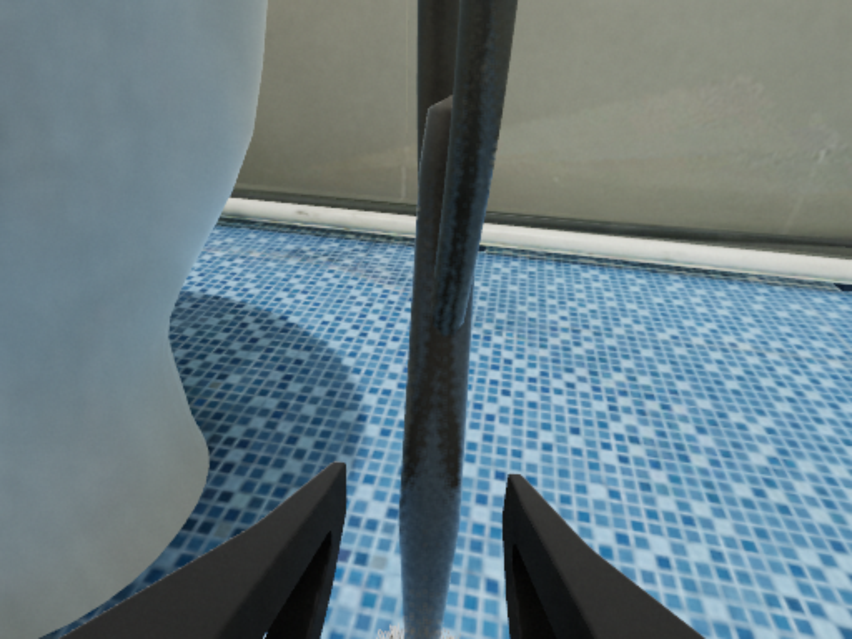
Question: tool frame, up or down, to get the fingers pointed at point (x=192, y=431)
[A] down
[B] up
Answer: A

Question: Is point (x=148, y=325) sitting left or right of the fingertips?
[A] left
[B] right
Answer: A

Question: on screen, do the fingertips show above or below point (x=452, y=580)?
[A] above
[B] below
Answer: A

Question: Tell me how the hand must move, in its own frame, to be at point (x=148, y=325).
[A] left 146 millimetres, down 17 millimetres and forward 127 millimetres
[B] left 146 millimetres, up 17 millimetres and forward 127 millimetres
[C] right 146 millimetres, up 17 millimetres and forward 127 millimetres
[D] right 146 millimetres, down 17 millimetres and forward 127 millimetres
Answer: A

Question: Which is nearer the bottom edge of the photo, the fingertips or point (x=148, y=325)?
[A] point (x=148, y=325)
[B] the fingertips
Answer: B

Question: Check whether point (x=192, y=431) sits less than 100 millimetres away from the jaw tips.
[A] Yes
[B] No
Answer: B

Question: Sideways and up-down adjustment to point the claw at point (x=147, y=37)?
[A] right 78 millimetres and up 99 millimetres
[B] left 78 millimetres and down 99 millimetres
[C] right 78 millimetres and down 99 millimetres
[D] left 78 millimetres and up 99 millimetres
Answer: D

